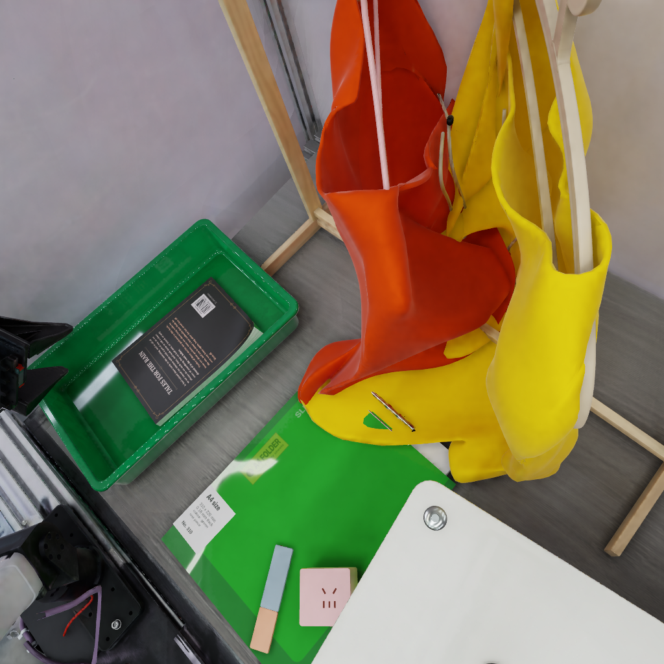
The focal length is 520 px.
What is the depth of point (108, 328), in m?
0.837
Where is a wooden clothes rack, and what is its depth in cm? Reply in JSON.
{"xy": [268, 87], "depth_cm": 60.8}
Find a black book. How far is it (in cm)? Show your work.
Pixel: (165, 380)
Edges: (134, 394), (237, 304)
Size in pixels = √((237 − 134)² + (394 − 304)²) = 137 px
Physical size ≈ 21.0 cm
Distance from the camera = focal length × physical size ÷ size in pixels = 520 × 21.0 ÷ 137 = 79.7 cm
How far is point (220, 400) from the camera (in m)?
0.785
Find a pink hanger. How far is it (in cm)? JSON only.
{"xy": [375, 87], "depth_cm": 36.9}
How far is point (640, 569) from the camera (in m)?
0.598
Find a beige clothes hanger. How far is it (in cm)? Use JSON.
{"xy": [559, 54], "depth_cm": 30.4}
